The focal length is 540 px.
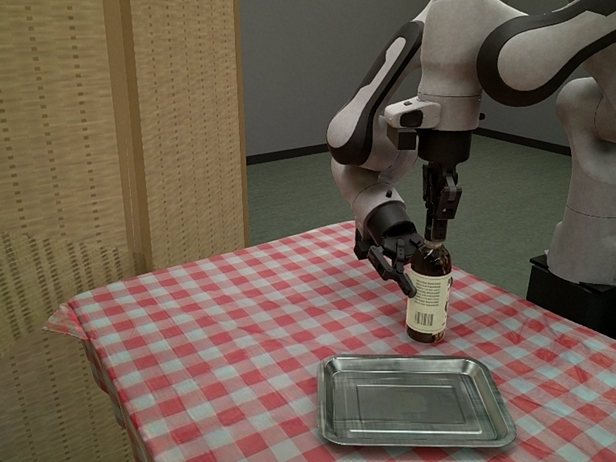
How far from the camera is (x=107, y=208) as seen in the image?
3.735 feet

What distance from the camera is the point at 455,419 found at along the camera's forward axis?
723 millimetres

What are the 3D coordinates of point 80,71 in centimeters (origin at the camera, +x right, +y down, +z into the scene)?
(-43.3, -30.3, 102.8)

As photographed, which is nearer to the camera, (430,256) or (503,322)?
(430,256)

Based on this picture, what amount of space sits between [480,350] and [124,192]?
77.6 centimetres

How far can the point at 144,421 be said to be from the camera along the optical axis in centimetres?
72.5

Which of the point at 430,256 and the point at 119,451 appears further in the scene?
the point at 119,451

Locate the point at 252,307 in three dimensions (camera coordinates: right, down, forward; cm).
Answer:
(-10.3, 14.2, 99.8)

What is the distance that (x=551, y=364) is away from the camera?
839mm

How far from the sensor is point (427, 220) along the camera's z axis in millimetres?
851

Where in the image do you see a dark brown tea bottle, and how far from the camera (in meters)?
(423, 260), 0.837 meters

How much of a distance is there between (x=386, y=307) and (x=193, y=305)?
357 mm

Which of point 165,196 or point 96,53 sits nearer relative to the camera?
point 96,53

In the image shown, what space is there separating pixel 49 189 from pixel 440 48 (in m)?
0.780

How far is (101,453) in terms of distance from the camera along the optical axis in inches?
51.44

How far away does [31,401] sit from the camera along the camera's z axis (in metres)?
1.161

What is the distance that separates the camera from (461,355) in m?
0.862

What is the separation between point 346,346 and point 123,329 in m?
0.383

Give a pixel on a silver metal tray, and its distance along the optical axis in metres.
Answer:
[391,396], 0.765 metres
